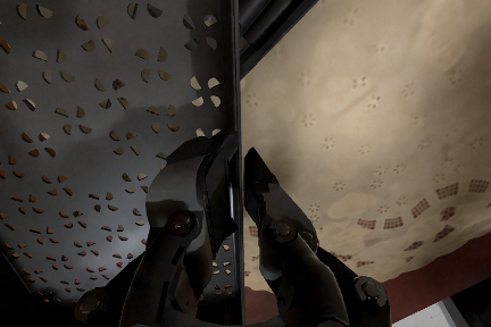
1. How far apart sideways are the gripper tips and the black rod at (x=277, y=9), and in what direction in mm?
24 mm to the right
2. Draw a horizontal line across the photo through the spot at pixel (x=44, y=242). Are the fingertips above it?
yes
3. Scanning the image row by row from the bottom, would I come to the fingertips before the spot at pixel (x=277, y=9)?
yes
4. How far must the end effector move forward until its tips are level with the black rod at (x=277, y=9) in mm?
approximately 66 mm
